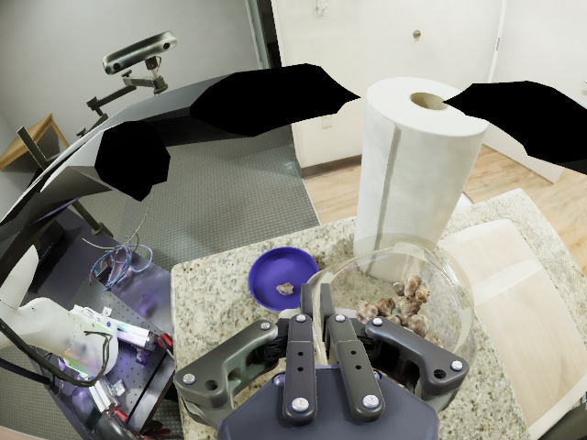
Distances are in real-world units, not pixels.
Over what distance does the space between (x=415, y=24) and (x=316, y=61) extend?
674 mm

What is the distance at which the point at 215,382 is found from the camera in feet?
0.313

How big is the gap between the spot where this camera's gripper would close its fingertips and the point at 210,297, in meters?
0.320

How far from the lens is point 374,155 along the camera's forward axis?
0.901 ft

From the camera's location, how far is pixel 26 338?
0.311m

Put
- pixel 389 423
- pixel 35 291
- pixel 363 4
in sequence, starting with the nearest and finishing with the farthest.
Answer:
pixel 389 423 < pixel 35 291 < pixel 363 4

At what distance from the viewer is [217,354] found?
110 mm

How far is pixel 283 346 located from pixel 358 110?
1.775 m

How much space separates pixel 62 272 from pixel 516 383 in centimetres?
141.0

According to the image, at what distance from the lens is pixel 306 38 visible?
1249 mm

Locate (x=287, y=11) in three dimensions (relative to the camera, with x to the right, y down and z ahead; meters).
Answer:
(-0.030, -1.043, 1.112)

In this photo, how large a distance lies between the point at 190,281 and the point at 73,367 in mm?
413

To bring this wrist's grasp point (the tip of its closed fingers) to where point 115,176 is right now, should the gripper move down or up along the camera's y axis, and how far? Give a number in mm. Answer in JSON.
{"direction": "up", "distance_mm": 55}

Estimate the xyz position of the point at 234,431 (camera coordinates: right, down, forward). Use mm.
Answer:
(-21, 73, 75)

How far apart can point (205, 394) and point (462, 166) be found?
277 mm

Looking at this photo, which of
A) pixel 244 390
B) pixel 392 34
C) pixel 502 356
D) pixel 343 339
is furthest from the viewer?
pixel 392 34

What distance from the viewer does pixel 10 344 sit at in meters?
0.279

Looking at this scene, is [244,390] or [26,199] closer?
[26,199]

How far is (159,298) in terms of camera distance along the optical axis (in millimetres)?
710

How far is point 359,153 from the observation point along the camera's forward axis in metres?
1.956

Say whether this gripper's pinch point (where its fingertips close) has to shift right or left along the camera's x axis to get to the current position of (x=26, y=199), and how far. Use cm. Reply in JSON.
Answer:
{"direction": "left", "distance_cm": 4.9}

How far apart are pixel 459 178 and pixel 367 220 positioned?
0.455ft

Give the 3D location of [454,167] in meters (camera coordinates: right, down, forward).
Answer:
(0.156, -0.051, 0.235)

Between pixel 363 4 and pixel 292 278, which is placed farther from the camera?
pixel 363 4

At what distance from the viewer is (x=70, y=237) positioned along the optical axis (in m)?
0.923

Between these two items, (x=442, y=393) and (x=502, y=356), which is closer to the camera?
(x=442, y=393)

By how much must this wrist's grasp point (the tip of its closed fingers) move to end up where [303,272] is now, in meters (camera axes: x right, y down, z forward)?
(0.001, 0.036, 0.273)
